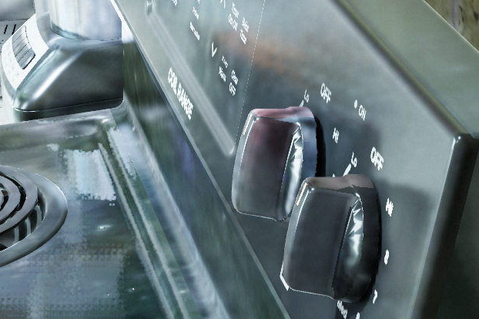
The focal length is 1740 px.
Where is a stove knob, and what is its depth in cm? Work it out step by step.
Pixel: (350, 238)
Opposite edges: (323, 295), (343, 175)
Apparent size = sqrt((343 - 323)^2 + (295 - 175)^2) = 122 px
Physical size: about 4.8 cm
Distance = focal length * physical size / apparent size = 1740 * 4.8 / 122 = 68.5 cm
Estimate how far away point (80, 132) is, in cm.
137.1
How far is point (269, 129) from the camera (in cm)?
74.5
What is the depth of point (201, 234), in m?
1.11
